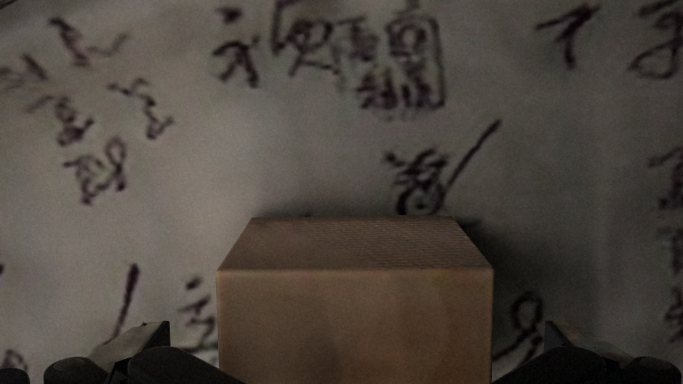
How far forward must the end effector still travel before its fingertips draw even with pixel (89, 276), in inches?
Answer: 0.8
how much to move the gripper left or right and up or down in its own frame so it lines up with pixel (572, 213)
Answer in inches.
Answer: 2.5 to the right, then 1.1 up
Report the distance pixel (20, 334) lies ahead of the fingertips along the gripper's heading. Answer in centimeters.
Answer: 1.9
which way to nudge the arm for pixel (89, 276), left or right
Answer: left
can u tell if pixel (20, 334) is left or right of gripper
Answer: left
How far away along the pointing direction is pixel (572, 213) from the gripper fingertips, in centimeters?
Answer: 1.9
